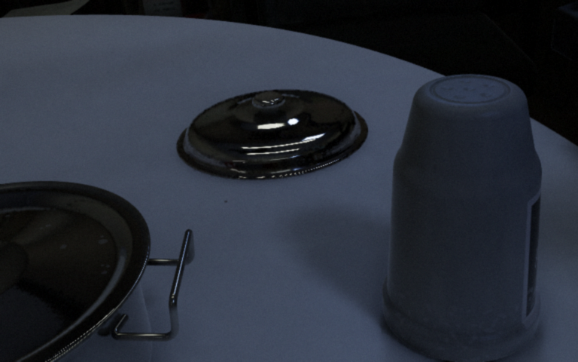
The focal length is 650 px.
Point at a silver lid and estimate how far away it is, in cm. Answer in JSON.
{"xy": [247, 124], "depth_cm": 30.7}
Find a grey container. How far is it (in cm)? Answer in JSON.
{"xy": [488, 277], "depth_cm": 16.9}
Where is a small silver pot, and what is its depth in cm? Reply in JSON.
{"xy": [132, 335], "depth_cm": 15.6}
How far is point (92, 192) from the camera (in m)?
0.204
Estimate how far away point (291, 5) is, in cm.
149.5
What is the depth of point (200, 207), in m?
0.269
